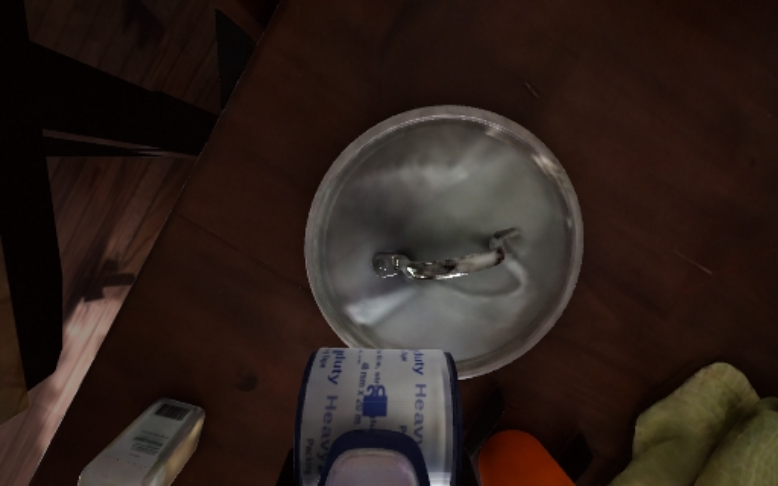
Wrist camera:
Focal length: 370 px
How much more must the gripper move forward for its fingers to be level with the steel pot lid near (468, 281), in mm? 120 millimetres
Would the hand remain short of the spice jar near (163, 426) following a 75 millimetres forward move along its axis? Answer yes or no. yes
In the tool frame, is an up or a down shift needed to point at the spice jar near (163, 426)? down
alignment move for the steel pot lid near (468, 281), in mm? 59 millimetres to the right and 37 millimetres up
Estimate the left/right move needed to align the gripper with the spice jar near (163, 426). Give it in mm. 167 millimetres to the left
